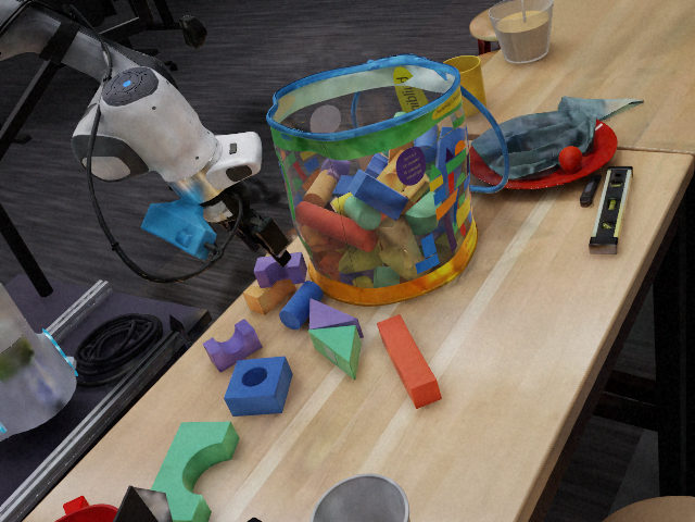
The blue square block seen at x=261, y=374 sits 1092 mm from the camera.
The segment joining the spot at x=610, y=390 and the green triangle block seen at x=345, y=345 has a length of 984 mm.
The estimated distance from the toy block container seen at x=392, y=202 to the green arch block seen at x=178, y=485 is 473 mm.
